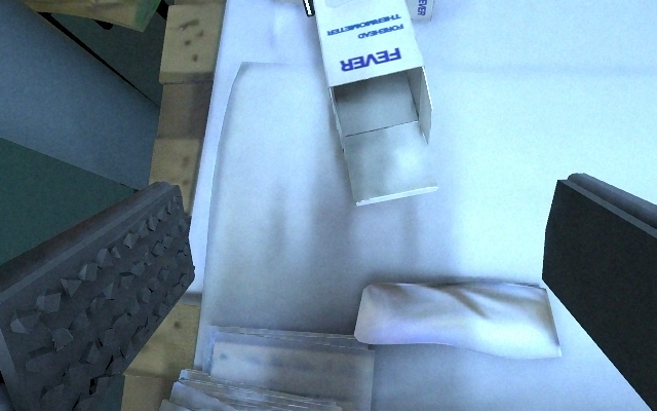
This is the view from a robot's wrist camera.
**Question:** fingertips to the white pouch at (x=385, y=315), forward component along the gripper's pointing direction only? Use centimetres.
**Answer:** 17.1cm

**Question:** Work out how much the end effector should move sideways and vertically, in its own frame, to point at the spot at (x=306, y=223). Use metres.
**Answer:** left 0.045m / down 0.097m

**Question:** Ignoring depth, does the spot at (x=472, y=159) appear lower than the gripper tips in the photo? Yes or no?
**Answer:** no

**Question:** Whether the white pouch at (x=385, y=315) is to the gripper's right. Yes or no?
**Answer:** yes

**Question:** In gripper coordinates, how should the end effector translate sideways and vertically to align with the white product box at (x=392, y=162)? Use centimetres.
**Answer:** right 1.8cm / down 1.4cm

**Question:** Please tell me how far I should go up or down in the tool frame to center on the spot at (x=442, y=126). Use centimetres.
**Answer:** down 1.7cm

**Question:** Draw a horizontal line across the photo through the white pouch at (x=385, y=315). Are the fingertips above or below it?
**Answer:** above

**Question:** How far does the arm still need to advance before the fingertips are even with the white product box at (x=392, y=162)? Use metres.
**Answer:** 0.124m

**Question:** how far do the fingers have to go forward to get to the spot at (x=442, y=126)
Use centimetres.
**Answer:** 27.6cm

